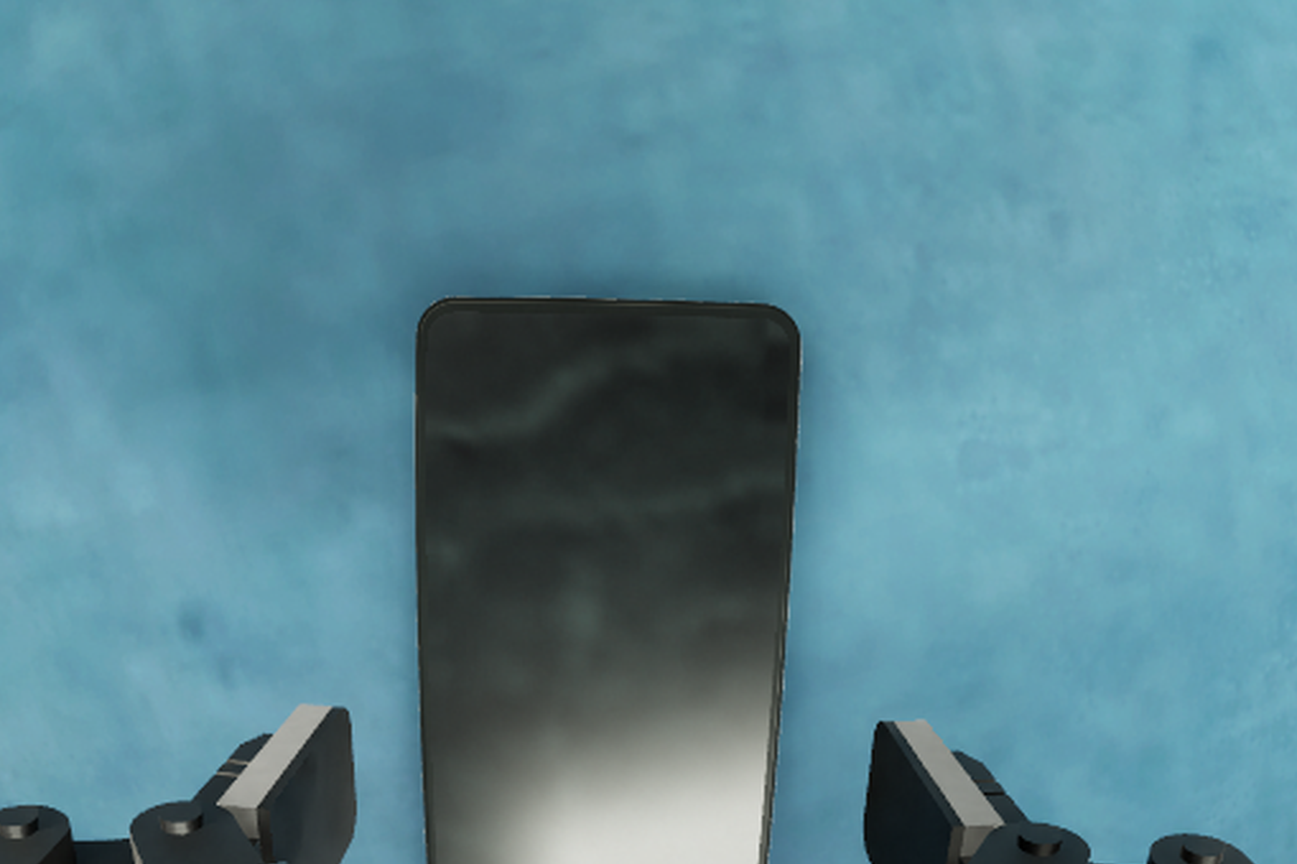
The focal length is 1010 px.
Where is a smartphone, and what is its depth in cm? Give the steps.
Location: (668, 651)
Edge pixels: (418, 635), (786, 643)
Apparent span = sqrt((786 - 418)^2 + (643 - 635)^2) = 368 px
Real span: about 7.1 cm
Depth = focal length * real span / apparent span = 1010 * 7.1 / 368 = 19.5 cm
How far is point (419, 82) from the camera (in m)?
0.184
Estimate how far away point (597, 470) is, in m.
0.187
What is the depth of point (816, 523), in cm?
19.6
